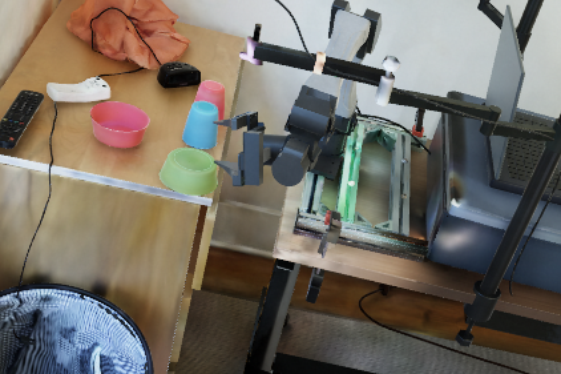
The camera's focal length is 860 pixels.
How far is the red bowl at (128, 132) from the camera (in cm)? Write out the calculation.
Actual span ≈ 12.1 cm
Opposite edges: (93, 124), (148, 124)
Apparent span = 148 - 93 = 55 px
Depth = focal length * actual span / apparent span = 860 * 12.1 / 55 = 189.2 cm
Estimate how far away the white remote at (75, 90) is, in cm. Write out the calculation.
Actual span ≈ 12.9 cm
Opposite edges: (48, 94), (108, 87)
Apparent span = sqrt((108 - 48)^2 + (94 - 87)^2) = 60 px
Depth = focal length * actual span / apparent span = 860 * 12.9 / 60 = 184.9 cm
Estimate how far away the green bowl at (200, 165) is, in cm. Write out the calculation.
Actual span ≈ 11.4 cm
Opposite edges: (159, 171), (216, 171)
Apparent span = 216 - 159 = 57 px
Depth = focal length * actual span / apparent span = 860 * 11.4 / 57 = 172.0 cm
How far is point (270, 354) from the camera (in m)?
2.246
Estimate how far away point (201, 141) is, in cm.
185.6
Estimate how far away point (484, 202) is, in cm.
172.1
